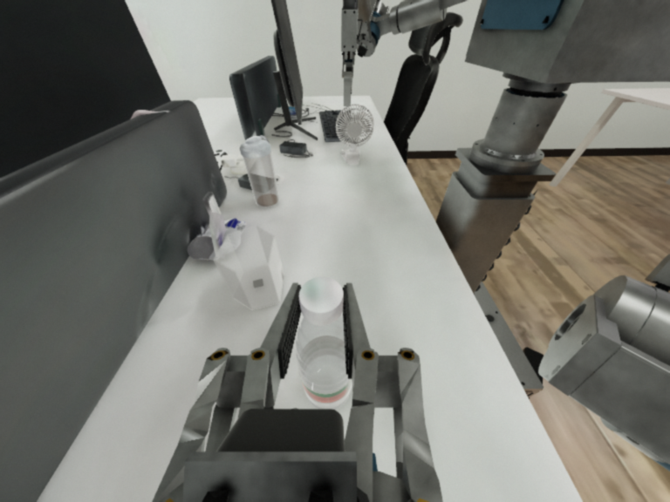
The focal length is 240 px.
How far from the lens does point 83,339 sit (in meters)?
0.305

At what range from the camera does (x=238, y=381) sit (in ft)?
0.357

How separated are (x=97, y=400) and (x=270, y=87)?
1461mm

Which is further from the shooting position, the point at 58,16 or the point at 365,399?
the point at 58,16

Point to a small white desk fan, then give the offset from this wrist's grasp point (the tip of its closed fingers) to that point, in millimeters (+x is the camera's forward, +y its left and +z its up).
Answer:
[353,131], offset (632, -75, 450)

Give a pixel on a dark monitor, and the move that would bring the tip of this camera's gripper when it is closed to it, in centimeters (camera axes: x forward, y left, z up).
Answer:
[283,44], offset (54.7, 14.8, 67.7)

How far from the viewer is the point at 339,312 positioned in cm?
17.6

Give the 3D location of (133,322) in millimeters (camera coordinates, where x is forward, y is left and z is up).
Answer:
(380, 321, -114)

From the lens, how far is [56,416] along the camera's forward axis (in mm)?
275

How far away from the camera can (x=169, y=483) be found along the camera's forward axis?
2.57 inches

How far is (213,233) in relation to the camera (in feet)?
1.576

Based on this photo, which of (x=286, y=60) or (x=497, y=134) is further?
(x=286, y=60)

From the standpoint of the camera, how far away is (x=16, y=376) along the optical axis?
0.791ft

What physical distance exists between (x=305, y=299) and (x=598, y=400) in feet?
0.478

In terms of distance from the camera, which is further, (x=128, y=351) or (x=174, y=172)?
(x=174, y=172)

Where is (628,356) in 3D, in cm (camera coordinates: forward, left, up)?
(8.2, -10.1, -3.7)

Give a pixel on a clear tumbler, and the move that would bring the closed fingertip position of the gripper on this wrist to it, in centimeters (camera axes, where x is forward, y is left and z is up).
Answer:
(266, 174), offset (42.3, 16.6, 23.3)

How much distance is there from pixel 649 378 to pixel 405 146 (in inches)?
57.86

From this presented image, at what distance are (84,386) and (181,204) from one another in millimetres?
336

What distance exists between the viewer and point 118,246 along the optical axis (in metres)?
0.356
